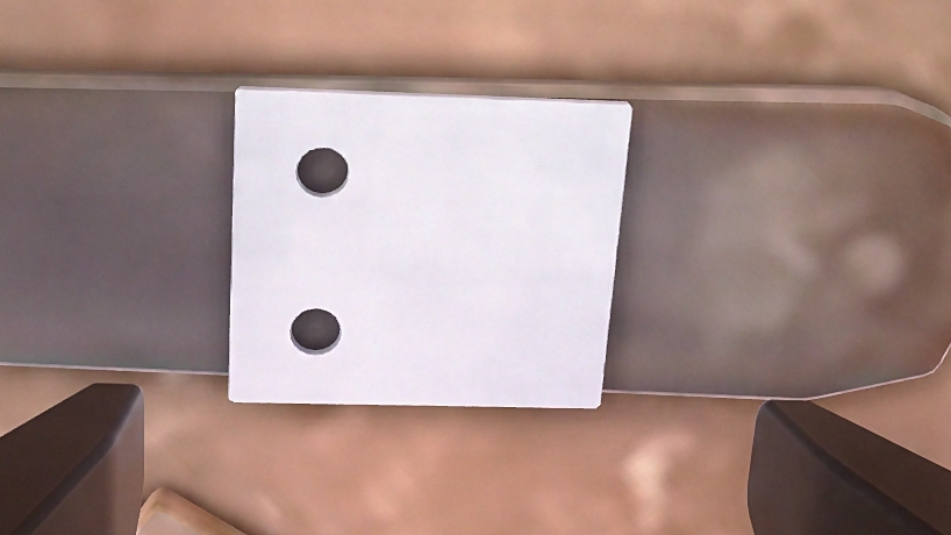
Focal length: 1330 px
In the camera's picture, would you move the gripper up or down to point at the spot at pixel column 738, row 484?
down
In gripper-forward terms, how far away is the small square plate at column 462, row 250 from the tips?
around 36 millimetres
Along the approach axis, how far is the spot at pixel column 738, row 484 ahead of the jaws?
around 45 millimetres
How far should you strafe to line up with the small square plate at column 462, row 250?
4 millimetres to the right
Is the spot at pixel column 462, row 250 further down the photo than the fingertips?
no
